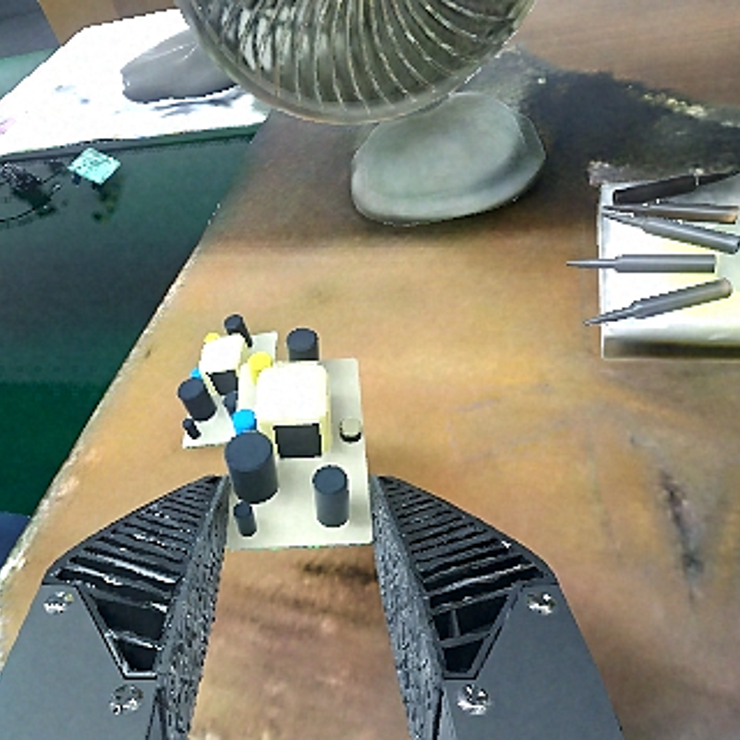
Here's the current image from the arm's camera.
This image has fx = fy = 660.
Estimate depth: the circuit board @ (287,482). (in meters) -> 0.161 m
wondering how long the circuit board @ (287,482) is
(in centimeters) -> 5.6 cm
